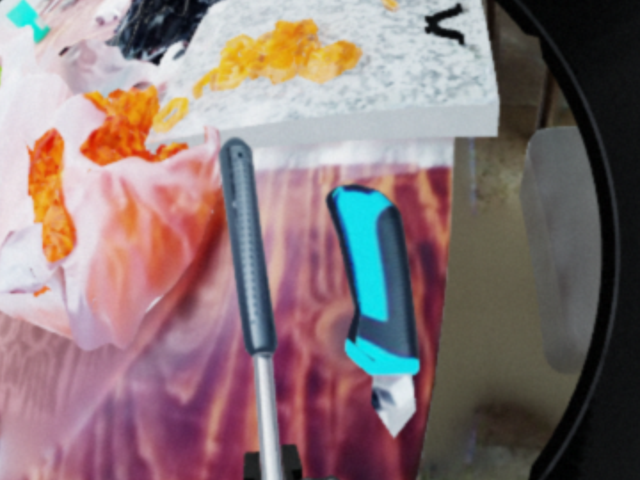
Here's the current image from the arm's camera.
> Please tell me the depth of point <230, 153> as seen from the camera.
25.7 cm
> Checking: how far is point <262, 31> from my camera right now?
38.4 cm
> Which object has the greater depth, point <372, 310> or point <242, 9>?
point <242, 9>
> Which of the two, point <415, 137> or point <148, 100>, is further from the camera?
point <148, 100>
> is the camera less than 20 cm away from point <230, 52>
no
